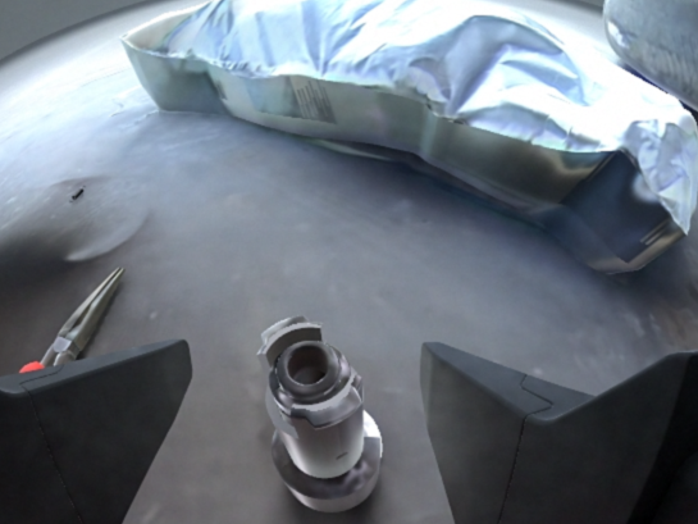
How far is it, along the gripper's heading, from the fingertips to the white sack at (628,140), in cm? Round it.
11 cm
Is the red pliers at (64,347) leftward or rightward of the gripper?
left
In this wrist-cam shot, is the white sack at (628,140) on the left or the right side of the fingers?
right
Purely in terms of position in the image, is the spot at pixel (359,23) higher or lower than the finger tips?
higher
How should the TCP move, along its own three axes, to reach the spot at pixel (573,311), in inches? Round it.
6 in right, then 1 in down, then 5 in forward
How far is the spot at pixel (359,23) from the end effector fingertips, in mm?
318 mm
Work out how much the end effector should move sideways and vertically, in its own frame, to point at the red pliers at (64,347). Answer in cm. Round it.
17 cm left, then 4 cm down
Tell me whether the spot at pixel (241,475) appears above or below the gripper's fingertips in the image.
below
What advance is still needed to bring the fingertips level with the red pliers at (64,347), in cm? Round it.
9 cm
